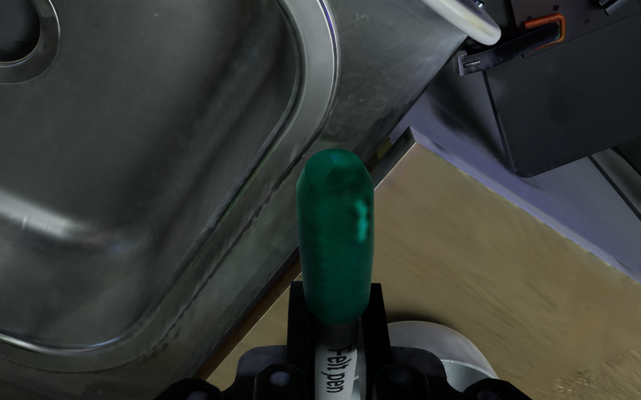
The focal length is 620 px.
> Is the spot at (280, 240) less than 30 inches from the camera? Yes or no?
Yes
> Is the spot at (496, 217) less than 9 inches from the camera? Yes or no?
No
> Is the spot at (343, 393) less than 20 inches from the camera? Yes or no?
Yes
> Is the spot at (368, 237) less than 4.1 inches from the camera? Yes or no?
No
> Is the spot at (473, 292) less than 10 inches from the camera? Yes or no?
No
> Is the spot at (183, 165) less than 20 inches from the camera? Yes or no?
No
